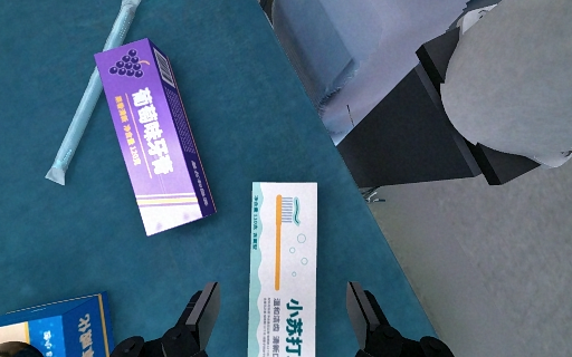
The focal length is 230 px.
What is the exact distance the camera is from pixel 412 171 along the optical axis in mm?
361

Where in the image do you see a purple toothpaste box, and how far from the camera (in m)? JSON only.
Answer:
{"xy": [172, 152], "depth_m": 0.216}

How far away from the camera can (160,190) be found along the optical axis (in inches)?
8.36

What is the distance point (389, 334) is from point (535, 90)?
0.697 feet

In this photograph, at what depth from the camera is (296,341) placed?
0.650 feet

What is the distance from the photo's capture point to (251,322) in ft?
0.654

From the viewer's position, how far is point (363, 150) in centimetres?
50.3

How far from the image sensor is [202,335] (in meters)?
0.123

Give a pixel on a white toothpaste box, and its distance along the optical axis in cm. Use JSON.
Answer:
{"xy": [294, 282], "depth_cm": 20.1}

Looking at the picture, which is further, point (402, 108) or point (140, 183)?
point (402, 108)

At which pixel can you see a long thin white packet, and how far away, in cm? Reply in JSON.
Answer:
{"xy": [80, 113], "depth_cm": 24.5}

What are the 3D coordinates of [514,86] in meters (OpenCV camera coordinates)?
(0.186, -0.075, 0.187)

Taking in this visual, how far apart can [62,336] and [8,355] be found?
3.2cm

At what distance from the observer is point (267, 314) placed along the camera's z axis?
0.200 metres

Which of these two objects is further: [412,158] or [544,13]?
[412,158]

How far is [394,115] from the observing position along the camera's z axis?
0.338m

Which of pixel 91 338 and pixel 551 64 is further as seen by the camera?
pixel 91 338

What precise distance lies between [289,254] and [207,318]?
88 mm

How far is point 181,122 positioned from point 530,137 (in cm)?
33.2

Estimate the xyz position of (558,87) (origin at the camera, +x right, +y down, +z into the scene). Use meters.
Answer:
(0.195, -0.065, 0.165)
